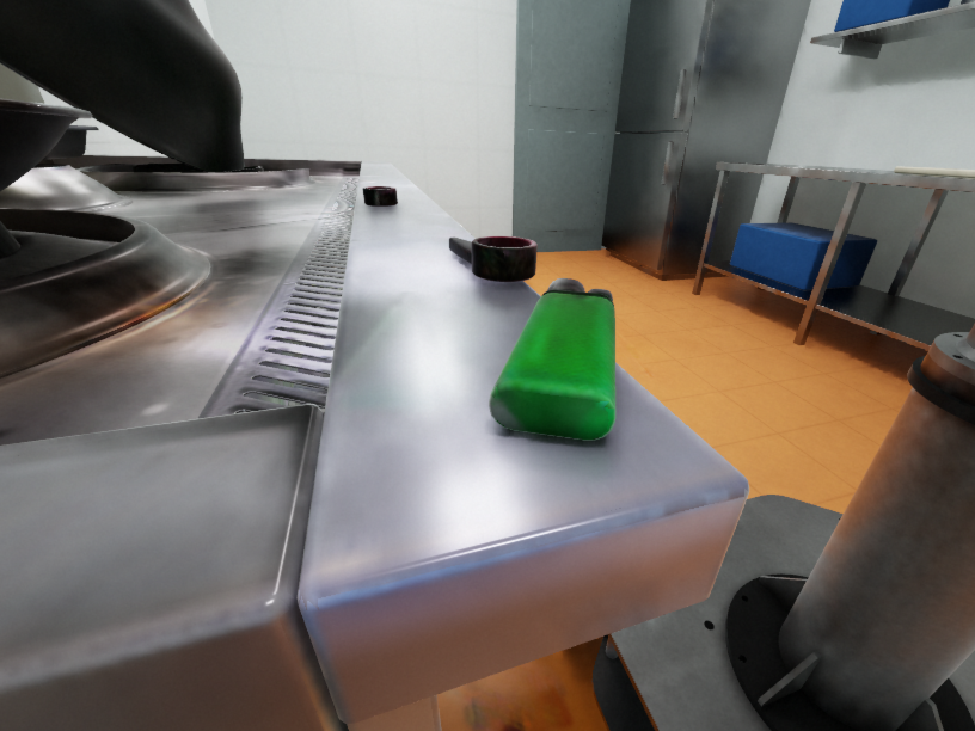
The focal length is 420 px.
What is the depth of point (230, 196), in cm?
70.1
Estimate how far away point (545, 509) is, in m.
0.067
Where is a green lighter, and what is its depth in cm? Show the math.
Position in the image: (547, 361)
Edge pixels: (512, 350), (615, 364)
Size in pixels = √((615 - 512)² + (364 - 350)²) = 104 px
Actual size ≈ 2.3 cm
Distance from the camera = focal length × actual size / size in pixels = 420 × 2.3 / 104 = 9.3 cm
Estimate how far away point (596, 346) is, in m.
0.096
